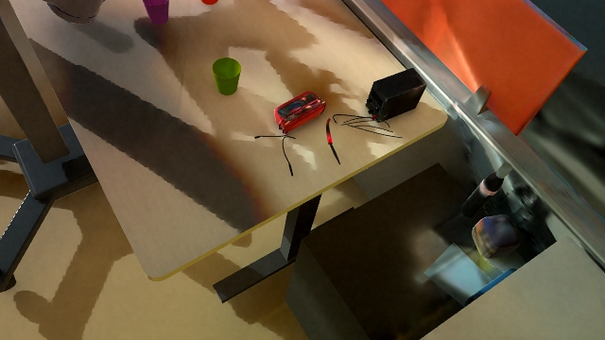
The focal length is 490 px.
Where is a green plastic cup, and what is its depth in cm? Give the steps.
Position in the image: (229, 79)
Edge pixels: (226, 57), (226, 95)
Size in pixels = 95 - 57 = 38 px
True size ~ 10.1 cm
Depth = focal length * true size / size in pixels = 490 * 10.1 / 38 = 130.2 cm
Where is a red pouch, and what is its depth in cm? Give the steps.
Position in the image: (292, 110)
Edge pixels: (276, 123), (320, 98)
Size in pixels = sqrt((320 - 276)**2 + (123 - 98)**2) = 51 px
True size ~ 13.8 cm
Depth = focal length * true size / size in pixels = 490 * 13.8 / 51 = 132.6 cm
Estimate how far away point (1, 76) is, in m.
1.397
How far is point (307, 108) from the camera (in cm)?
130.2
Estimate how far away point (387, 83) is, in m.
1.304
